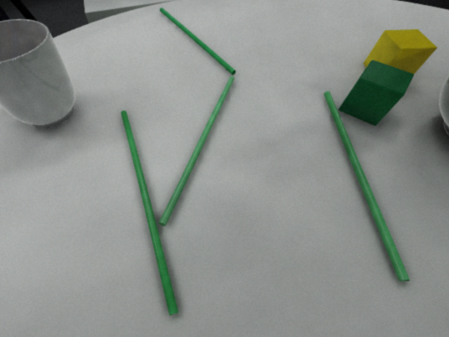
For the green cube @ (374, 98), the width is 5.1 centimetres.
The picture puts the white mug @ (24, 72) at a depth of 23.0 centimetres.
